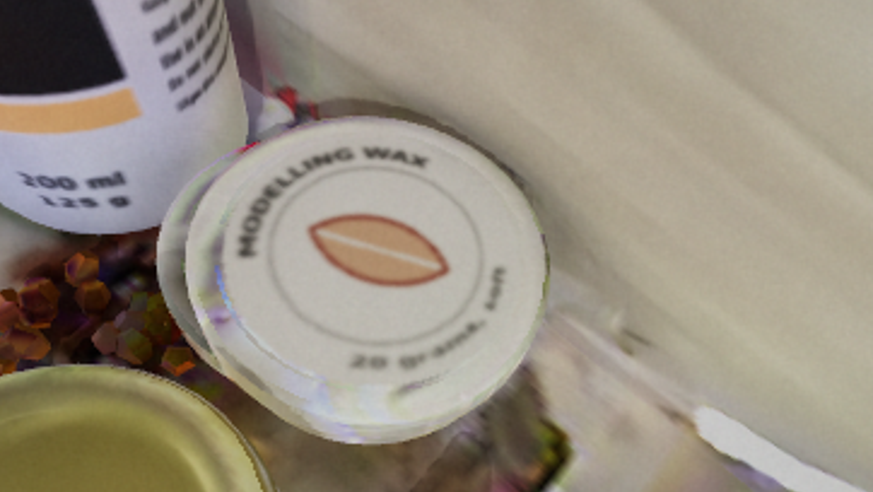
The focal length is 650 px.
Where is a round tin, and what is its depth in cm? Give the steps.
Location: (353, 242)
Endpoints: (245, 152), (489, 396)
Size in the image = √((489 - 245)² + (396 - 152)²) = 345 px
Actual size ≈ 5.1 cm
Distance = focal length · actual size / size in the image = 650 · 5.1 / 345 = 9.6 cm
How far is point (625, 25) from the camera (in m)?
0.079
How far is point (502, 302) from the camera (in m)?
0.095
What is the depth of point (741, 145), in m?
0.080
